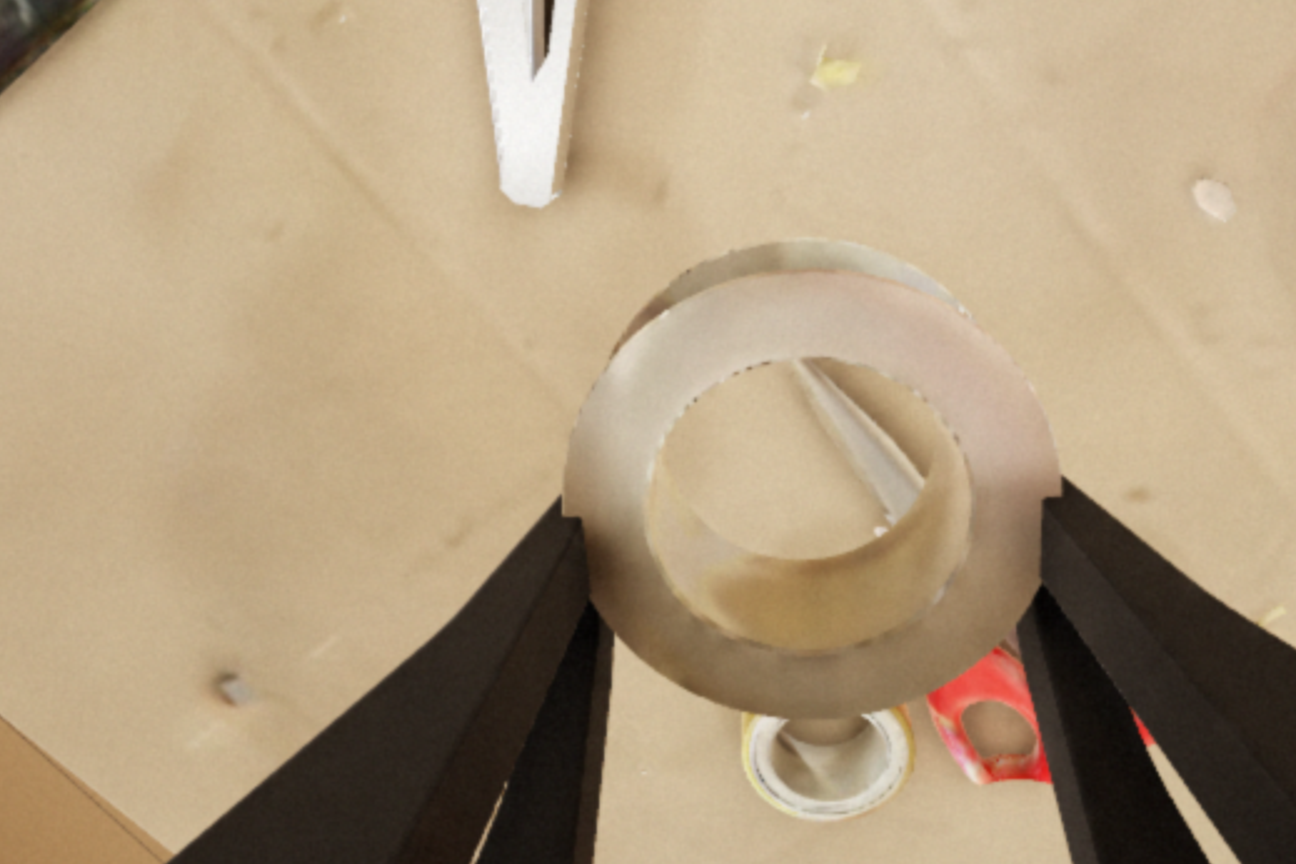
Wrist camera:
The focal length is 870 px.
**Question:** how wide would u say the white spool is
Measure in centimetres. Format: JSON
**Answer:** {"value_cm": 5.5}

**Question:** Can you tell how far the yellow tape roll is from the camera in centimetres? Format: JSON
**Answer:** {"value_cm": 26.5}

**Question:** What's the camera's distance to the white spool in centimetres? Format: JSON
**Answer:** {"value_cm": 9.8}

